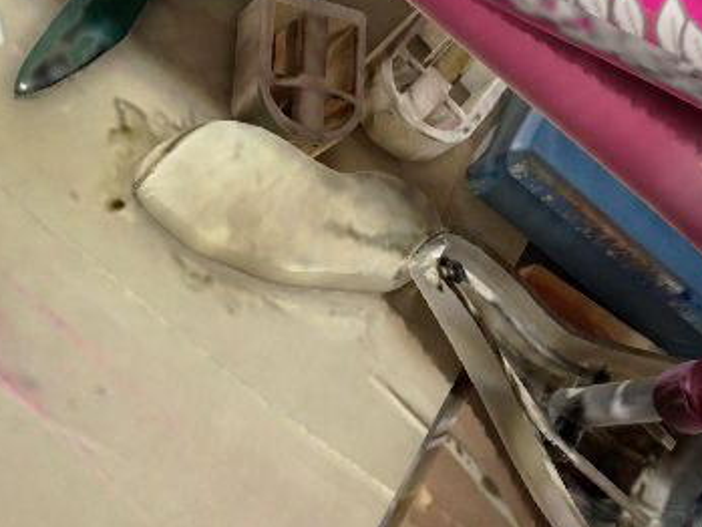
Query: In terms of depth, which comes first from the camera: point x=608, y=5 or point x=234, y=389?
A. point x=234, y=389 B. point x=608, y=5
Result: B
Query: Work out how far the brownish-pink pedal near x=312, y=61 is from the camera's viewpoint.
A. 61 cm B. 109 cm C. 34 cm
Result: A
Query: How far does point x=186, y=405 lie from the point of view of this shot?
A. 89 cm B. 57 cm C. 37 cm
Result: B
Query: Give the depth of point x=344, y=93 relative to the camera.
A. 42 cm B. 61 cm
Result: B
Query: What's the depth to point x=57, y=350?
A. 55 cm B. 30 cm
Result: A
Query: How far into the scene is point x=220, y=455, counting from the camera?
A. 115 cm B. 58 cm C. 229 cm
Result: B
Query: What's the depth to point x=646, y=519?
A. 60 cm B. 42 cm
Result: A
